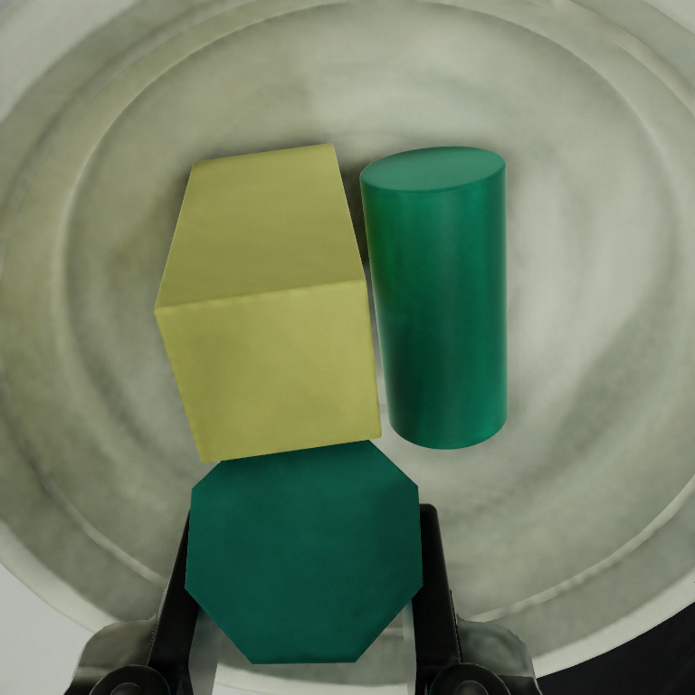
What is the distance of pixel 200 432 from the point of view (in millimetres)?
105

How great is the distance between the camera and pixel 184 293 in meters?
0.095

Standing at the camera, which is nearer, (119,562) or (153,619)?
(153,619)

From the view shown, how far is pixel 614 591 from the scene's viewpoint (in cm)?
14.2

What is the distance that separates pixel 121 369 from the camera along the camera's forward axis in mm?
157

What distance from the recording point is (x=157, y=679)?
0.332 ft

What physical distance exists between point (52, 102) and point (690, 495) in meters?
0.131

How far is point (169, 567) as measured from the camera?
14.9 centimetres

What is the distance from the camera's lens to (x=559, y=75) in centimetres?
12.5

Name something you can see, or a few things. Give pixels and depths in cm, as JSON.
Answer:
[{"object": "yellow block", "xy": [243, 245], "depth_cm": 10.6}, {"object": "green cylinder", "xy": [442, 342], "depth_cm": 13.7}, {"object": "green eight sided block", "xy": [253, 533], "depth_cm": 10.9}]

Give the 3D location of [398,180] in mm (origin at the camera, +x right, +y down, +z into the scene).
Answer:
(10, -31, 128)

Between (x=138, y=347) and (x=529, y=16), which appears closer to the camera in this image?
(x=529, y=16)

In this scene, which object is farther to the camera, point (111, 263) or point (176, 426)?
point (176, 426)

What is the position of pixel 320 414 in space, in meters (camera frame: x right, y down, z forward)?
(-0.004, 0.010, 0.105)

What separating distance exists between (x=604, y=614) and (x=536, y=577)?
1.6 cm

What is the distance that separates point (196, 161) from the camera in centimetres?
14.0

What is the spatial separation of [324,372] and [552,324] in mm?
82

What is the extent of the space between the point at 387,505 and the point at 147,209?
0.259 ft
